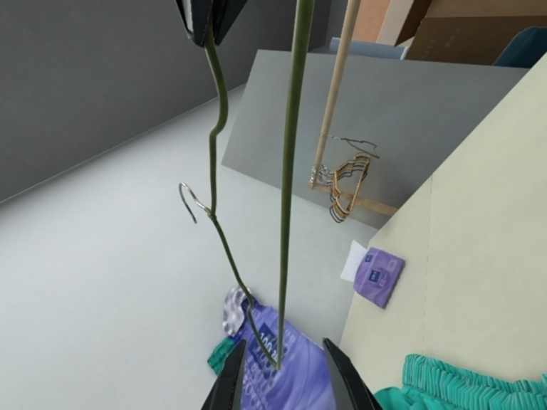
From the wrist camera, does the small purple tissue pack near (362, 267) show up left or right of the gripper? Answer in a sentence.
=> With respect to the fingers, the small purple tissue pack near (362, 267) is located on the right.
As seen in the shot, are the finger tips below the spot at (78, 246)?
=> Yes.
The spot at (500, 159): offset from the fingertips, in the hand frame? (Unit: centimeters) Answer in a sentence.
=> The TCP reaches the spot at (500, 159) after a tool-frame translation of 32.9 cm to the right, 12.9 cm up and 16.1 cm forward.
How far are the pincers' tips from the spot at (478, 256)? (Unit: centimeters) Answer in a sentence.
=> The separation between the fingertips and the spot at (478, 256) measures 27.1 cm.
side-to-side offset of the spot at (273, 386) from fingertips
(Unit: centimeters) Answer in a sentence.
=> The TCP must translate sideways to align with the spot at (273, 386), by 0.7 cm to the left.
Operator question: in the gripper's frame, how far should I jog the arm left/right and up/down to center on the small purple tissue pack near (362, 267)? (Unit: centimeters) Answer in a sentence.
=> In gripper coordinates, pointing the fingers straight at the small purple tissue pack near (362, 267) calls for a shift of 22.0 cm to the right and 12.9 cm down.
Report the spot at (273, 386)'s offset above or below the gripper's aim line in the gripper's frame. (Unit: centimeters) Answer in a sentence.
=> In the wrist camera image, the vertical offset of the spot at (273, 386) from the gripper's pointing line is 38.5 cm down.
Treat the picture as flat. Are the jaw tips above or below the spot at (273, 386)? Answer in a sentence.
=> The jaw tips appear above the spot at (273, 386) in the picture.
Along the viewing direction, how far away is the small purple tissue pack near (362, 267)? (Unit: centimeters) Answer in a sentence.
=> The small purple tissue pack near (362, 267) is at a depth of 41.0 cm.
